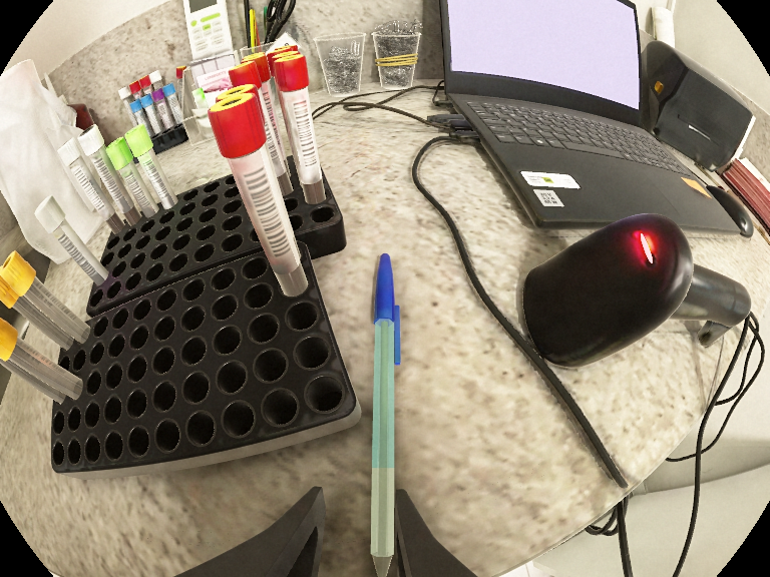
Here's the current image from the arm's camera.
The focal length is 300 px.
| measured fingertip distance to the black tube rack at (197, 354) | 10.0 cm |
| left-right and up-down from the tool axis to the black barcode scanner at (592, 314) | right 9.9 cm and up 6.0 cm |
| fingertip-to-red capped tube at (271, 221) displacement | left 3.0 cm, up 9.5 cm and forward 2.4 cm |
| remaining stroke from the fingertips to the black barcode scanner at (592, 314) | 3.0 cm |
